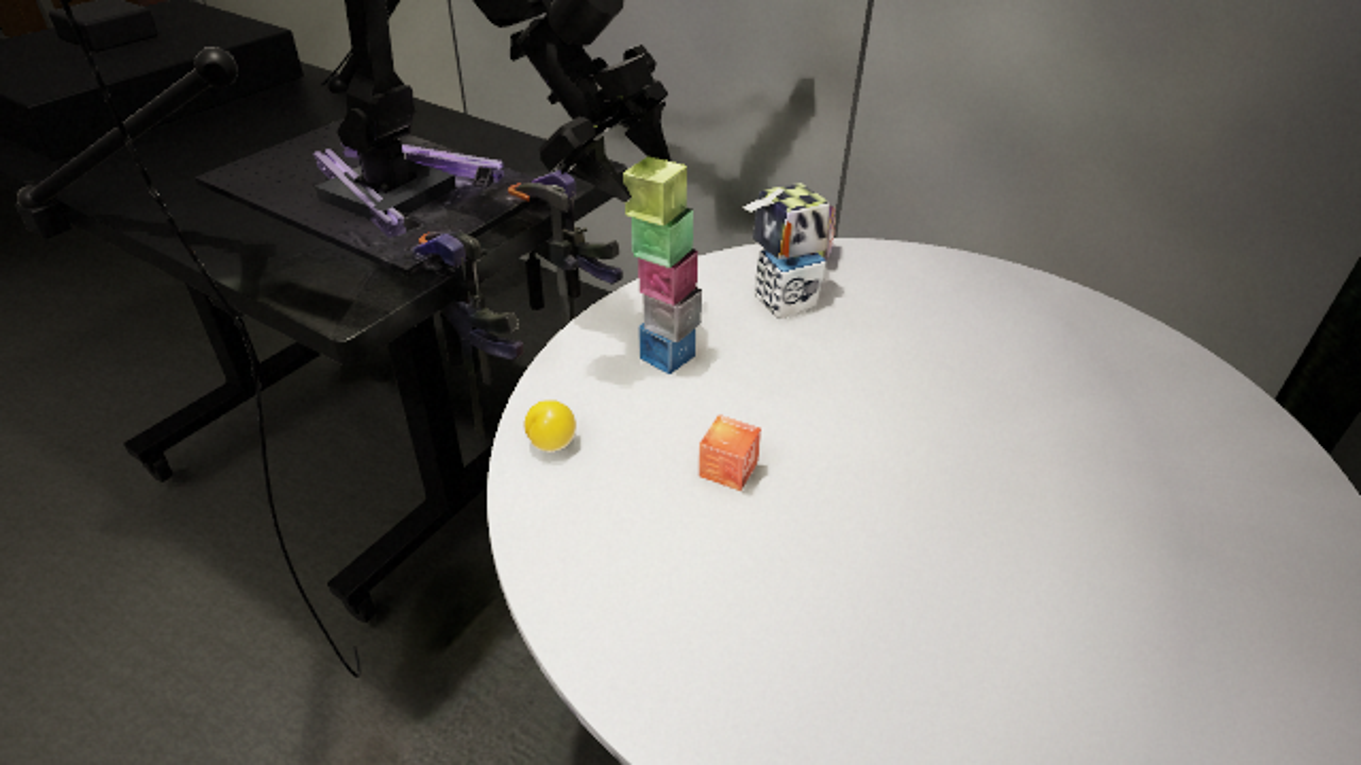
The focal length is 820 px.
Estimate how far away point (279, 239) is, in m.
1.150
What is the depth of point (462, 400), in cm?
215.7
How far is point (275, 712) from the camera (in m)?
1.488
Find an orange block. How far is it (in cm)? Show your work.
Pixel: (741, 447)
Edges: (718, 482), (739, 421)
Apparent size = sqrt((739 - 718)^2 + (482 - 421)^2) = 65 px
Real size: about 7.2 cm
Distance = focal length * real size / apparent size = 820 * 7.2 / 65 = 90.8 cm
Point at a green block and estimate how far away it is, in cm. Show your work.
Pixel: (670, 247)
Edges: (632, 238), (692, 238)
Apparent size = 692 - 632 = 60 px
Real size: about 7.4 cm
Distance = focal length * real size / apparent size = 820 * 7.4 / 60 = 101.1 cm
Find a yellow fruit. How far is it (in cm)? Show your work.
Pixel: (558, 426)
Edges: (531, 407), (568, 443)
Apparent size = sqrt((568 - 531)^2 + (443 - 407)^2) = 52 px
Real size: about 5.9 cm
Distance = focal length * real size / apparent size = 820 * 5.9 / 52 = 93.0 cm
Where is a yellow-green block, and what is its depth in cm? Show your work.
Pixel: (666, 188)
Edges: (654, 159), (654, 223)
Apparent size = 223 - 159 = 64 px
Real size: about 7.6 cm
Distance = focal length * real size / apparent size = 820 * 7.6 / 64 = 97.4 cm
